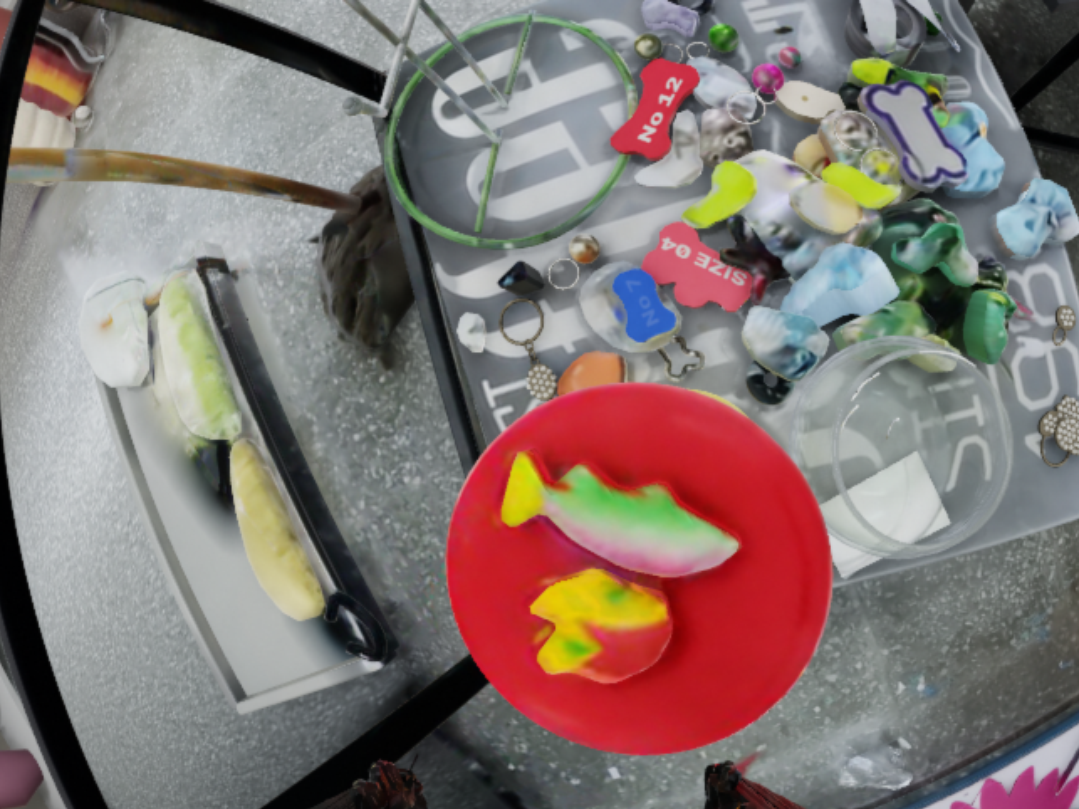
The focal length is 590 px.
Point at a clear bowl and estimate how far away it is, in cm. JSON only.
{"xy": [900, 452], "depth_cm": 24.4}
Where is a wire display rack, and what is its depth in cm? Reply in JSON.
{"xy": [596, 202], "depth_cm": 26.0}
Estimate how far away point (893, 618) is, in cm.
61.6
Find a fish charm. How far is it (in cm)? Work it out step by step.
Location: (589, 638)
Endpoints: (555, 626), (672, 626)
Apparent size = 672 - 555 = 117 px
Physical size ≈ 2.5 cm
Depth = focal length * physical size / apparent size = 590 * 2.5 / 117 = 12.6 cm
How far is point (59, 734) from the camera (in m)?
0.114
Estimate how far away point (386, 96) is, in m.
0.167
